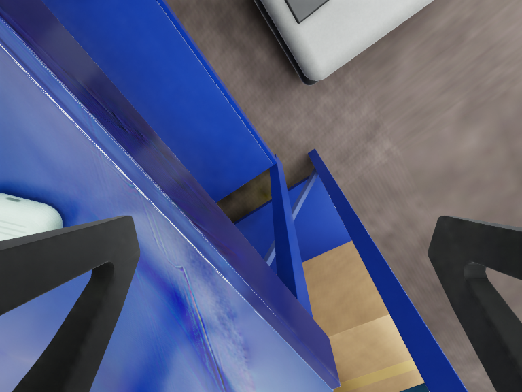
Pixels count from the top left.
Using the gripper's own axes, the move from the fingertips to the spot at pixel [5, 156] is 18.3 cm to the left, 1.0 cm down and 11.3 cm forward.
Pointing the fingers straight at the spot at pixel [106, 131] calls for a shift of 10.9 cm to the left and 0.6 cm up.
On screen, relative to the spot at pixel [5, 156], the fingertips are lower.
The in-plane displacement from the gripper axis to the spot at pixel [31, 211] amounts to 16.4 cm to the left and 4.5 cm down.
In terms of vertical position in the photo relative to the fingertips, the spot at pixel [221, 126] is further up.
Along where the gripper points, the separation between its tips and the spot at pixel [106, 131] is 11.4 cm.
